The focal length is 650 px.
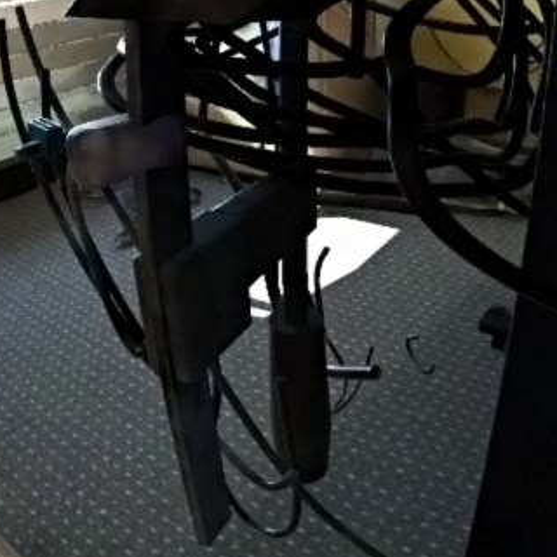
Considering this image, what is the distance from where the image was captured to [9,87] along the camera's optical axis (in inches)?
9.91

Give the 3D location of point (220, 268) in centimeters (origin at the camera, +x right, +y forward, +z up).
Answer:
(-1.7, 18.4, 0.3)

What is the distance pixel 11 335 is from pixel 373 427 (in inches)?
30.61

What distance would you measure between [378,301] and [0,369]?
79.5cm

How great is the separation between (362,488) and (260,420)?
8.76 inches

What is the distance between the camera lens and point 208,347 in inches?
7.38

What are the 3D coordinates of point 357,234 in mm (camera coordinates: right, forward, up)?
(205, 1666, 115)

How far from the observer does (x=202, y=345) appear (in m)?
0.18

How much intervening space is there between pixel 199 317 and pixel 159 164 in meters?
0.05

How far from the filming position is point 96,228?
174.3 cm

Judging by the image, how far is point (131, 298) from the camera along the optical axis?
4.652 ft

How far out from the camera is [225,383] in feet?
0.82

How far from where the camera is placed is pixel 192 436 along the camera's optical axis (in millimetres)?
199

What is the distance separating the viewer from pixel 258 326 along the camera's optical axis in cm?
130.9

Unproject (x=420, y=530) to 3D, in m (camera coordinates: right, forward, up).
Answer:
(0.187, 0.839, -0.353)

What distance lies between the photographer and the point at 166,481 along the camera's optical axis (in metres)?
0.95
